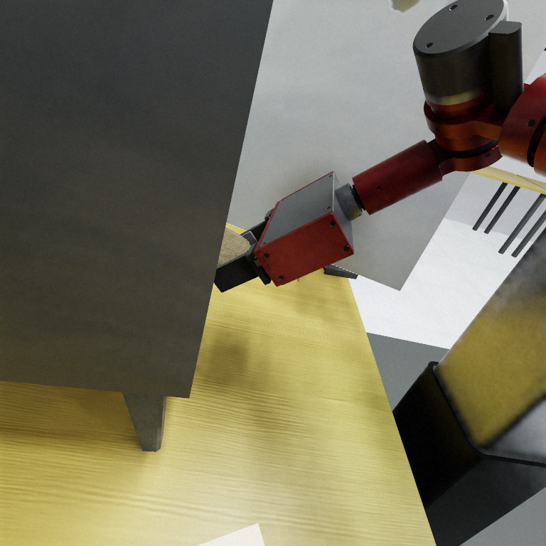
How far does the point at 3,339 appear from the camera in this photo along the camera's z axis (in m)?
0.261

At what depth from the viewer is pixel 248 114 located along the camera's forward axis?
0.183 meters

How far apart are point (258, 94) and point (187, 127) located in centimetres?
35.0

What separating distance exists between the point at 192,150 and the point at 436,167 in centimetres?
22.4

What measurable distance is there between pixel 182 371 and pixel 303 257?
0.149 metres

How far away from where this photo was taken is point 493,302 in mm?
469

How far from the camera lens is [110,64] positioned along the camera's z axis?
0.166 m

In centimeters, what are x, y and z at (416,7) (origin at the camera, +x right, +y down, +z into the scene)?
(16.8, -31.1, 39.1)

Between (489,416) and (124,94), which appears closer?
(124,94)

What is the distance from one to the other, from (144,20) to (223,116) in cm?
5.3

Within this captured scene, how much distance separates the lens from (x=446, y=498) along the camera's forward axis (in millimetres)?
501

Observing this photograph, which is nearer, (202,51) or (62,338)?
(202,51)

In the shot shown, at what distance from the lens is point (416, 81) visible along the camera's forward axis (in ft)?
1.390

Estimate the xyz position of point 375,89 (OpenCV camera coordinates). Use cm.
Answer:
(13.4, -24.1, 44.1)

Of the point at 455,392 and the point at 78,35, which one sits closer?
the point at 78,35

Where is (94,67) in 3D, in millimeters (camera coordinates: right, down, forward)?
(-89, -102, 166)

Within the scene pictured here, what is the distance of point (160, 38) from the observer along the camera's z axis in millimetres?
161

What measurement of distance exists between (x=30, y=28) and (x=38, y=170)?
70 mm

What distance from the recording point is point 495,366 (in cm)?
44.4

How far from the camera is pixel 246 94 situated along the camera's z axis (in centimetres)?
17.8

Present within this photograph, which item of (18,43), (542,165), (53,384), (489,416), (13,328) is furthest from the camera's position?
(489,416)

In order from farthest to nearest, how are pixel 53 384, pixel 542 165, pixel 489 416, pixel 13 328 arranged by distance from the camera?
pixel 489 416 → pixel 53 384 → pixel 13 328 → pixel 542 165

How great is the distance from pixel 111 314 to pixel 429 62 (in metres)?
0.292
